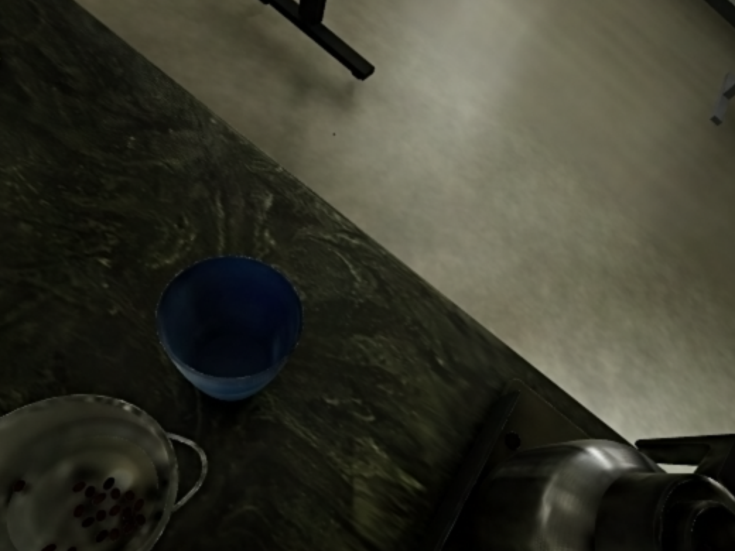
estimated depth of the blue cup at (256, 327): 37.4 centimeters.
true width of the blue cup at (256, 327): 8.9 centimeters.
